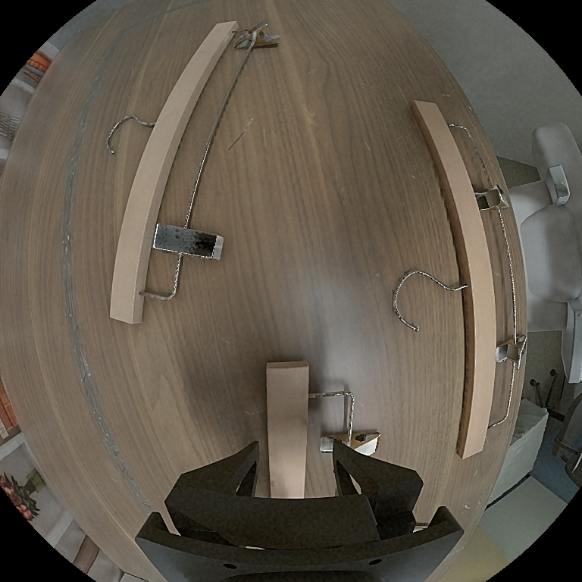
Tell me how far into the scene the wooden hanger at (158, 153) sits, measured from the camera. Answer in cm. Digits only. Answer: 15.4
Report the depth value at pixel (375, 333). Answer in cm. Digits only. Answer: 17.0
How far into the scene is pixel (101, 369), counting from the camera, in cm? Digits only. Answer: 16.8
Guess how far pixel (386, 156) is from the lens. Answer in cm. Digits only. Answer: 17.0
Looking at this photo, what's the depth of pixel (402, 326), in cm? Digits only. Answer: 17.1
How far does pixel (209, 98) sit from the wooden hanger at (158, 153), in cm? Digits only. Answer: 7.8
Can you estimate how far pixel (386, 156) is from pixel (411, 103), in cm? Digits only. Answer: 8.7
